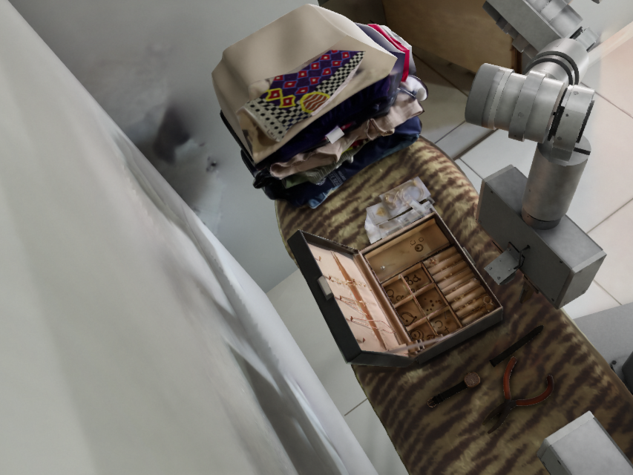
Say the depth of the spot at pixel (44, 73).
0.822 m.
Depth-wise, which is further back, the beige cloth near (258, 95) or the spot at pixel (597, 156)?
The spot at pixel (597, 156).
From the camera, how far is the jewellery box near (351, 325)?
0.769 m.
